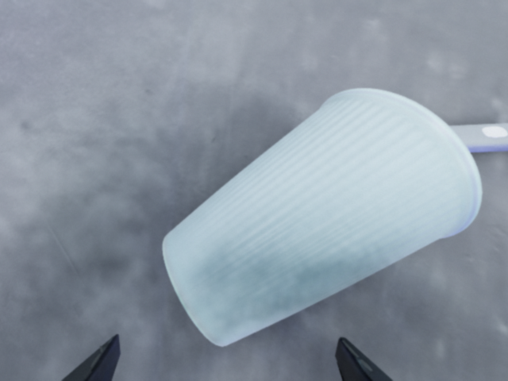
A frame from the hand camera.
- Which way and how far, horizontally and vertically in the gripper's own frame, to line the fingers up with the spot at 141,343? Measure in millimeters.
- The gripper should go 47 mm to the left and 27 mm down.
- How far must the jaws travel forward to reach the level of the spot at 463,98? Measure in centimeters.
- Around 11.8 cm to go.
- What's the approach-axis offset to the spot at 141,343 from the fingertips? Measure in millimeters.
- 26 mm in the pointing direction.
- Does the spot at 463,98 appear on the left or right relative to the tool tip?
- Looks like right.
